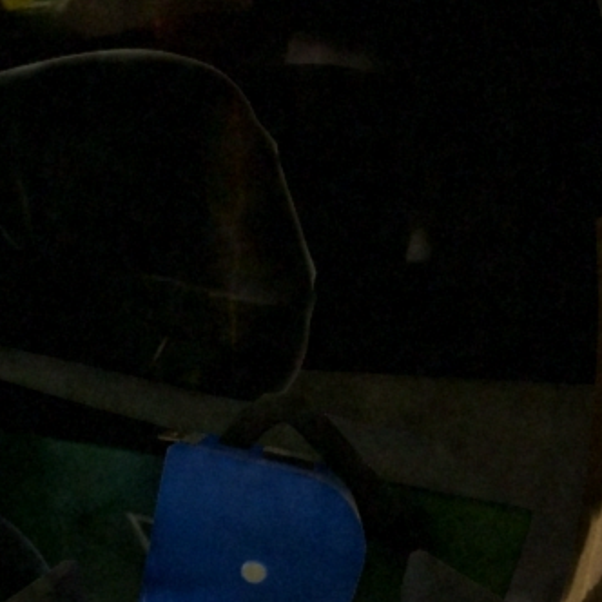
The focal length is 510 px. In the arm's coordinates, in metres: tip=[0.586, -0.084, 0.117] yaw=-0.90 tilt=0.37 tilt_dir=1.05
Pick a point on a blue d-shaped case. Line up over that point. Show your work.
Blue d-shaped case: pixel (225, 532)
Going straight down, the gripper lands at: (254, 549)
Error right in the picture ~ -0.008 m
Error up in the picture ~ 0.004 m
Picture right, in the arm's axes = (cos(yaw), sin(yaw)) = (cos(-0.90), sin(-0.90)) = (0.622, -0.783)
Picture up, in the arm's axes = (-sin(yaw), cos(yaw)) = (0.783, 0.622)
Move = error right * picture right + error up * picture up = -0.008 * (0.622, -0.783) + 0.004 * (0.783, 0.622) = (-0.002, 0.009) m
Goal = tip + move = (0.586, -0.084) + (-0.002, 0.009) = (0.584, -0.075) m
Distance to move = sqrt((-0.002)**2 + 0.009**2) = 0.009 m
Lined up before the move (within 0.02 m)? 0.009 < 0.02, so yes
